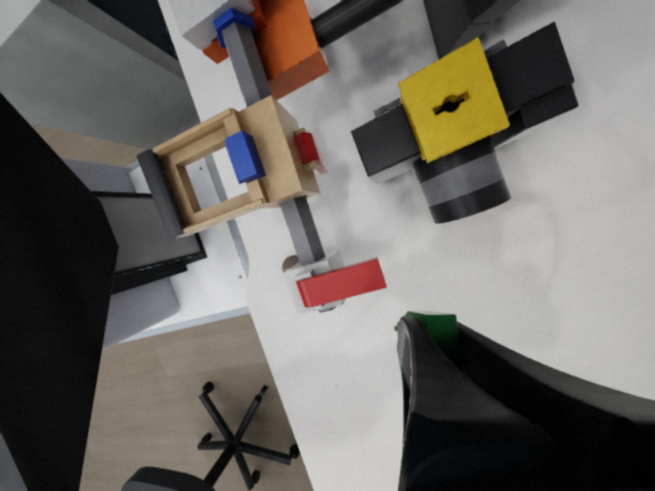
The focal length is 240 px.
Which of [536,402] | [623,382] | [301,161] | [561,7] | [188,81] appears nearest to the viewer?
[536,402]

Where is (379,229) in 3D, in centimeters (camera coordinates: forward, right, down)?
(23.6, 5.2, -1.6)

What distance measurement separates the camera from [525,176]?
0.196 meters

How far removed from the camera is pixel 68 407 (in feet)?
0.827

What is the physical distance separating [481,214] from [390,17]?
0.188 m

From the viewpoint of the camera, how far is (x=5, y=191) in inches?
10.31

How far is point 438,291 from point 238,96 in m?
0.290

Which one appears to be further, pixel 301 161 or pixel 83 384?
pixel 83 384

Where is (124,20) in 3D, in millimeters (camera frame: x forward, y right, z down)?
(655, -565, -624)

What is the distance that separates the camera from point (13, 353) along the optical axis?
224 mm

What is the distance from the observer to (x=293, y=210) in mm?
141

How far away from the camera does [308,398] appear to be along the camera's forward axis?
0.965 ft

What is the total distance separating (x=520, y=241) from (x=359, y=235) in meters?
0.140

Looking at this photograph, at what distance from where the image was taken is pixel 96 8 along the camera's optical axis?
0.552 meters

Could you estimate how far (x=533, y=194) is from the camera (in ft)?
0.645

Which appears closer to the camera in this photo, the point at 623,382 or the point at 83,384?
the point at 623,382

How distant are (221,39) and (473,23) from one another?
0.541ft

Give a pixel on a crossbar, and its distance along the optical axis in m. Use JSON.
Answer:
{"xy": [238, 41], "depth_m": 0.132}
